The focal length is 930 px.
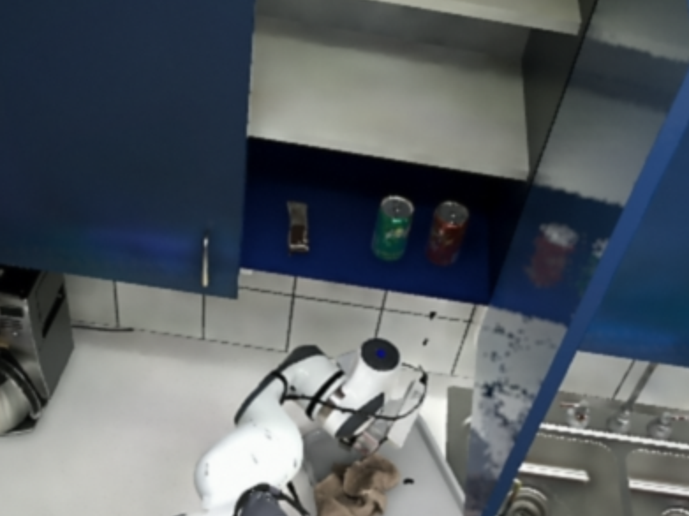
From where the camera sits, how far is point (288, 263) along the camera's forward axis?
155.4cm

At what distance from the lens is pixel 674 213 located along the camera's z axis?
136.4 cm

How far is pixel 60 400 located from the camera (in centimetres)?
207.1

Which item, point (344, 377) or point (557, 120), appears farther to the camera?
point (344, 377)

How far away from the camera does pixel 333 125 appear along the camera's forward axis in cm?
141.3

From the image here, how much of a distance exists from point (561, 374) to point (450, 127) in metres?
0.574

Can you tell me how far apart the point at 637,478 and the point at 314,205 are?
115.0cm

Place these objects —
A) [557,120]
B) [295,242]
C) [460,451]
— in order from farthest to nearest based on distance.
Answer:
[460,451], [295,242], [557,120]

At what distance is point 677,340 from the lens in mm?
1553

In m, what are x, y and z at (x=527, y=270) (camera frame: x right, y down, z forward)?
(0.244, 0.017, 1.235)

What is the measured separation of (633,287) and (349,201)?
51.8 centimetres

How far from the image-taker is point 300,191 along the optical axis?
66.34 inches

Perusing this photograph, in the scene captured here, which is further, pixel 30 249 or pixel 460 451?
pixel 460 451

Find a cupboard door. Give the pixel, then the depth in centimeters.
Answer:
(538, 298), 111.9 centimeters

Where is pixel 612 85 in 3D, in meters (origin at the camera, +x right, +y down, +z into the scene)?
(0.276, -0.178, 0.967)

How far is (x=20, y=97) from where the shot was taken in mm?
1329

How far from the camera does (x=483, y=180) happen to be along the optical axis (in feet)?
5.821

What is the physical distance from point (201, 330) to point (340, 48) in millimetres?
897
